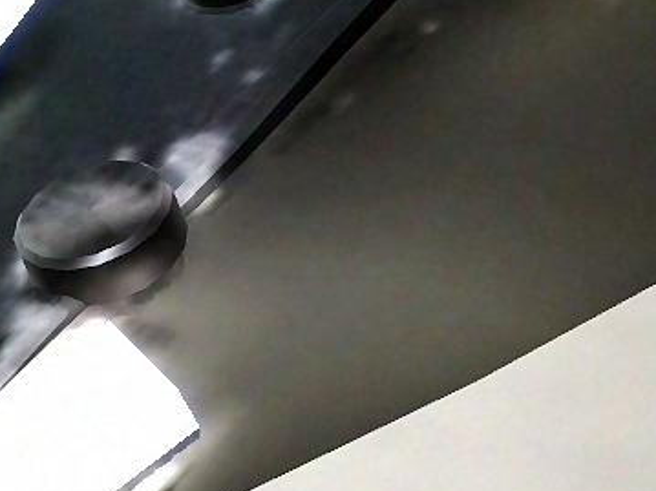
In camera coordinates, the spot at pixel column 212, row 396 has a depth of 0.339m.
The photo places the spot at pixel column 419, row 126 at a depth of 0.370m.
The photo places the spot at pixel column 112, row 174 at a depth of 0.368m.
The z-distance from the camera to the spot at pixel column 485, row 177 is 0.357m.
